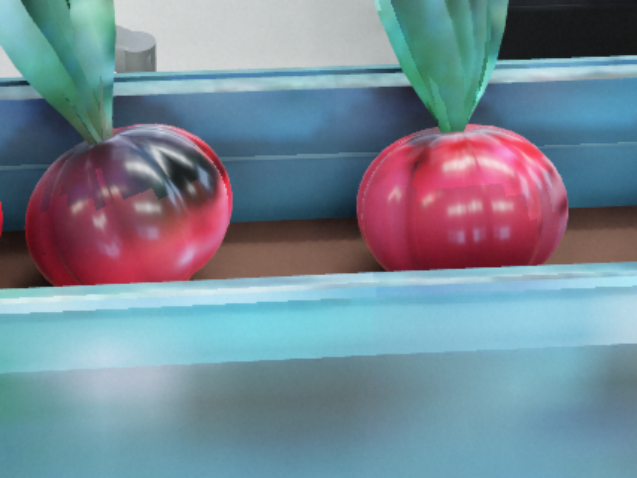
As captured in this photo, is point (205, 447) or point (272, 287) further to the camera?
point (205, 447)

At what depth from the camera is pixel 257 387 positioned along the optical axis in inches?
20.65

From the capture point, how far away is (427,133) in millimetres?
558

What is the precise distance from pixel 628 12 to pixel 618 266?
1.318 m

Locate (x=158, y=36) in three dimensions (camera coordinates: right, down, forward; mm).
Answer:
(-141, -179, 2045)

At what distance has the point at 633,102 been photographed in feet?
1.942

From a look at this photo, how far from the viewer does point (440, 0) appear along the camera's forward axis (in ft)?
1.796

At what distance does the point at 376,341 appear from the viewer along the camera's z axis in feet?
1.699

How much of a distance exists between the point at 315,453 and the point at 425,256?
0.053 m

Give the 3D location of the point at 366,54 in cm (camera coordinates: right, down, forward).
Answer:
(4.2, -16.2, 202.7)

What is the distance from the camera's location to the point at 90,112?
1.808 feet

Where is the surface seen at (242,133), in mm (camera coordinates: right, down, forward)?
(-19, -27, 586)

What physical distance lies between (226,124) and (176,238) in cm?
5.7

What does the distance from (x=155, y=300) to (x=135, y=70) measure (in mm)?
1375

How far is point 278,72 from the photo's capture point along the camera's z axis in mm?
584

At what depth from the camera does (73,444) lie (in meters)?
0.531

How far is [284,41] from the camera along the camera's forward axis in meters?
2.043

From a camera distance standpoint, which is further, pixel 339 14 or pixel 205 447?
pixel 339 14

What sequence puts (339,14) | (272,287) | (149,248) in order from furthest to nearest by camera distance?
(339,14)
(149,248)
(272,287)

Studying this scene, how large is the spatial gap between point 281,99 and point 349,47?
1.462 meters

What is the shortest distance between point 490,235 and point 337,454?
0.205 ft

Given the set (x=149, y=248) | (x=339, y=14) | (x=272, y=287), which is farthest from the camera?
(x=339, y=14)
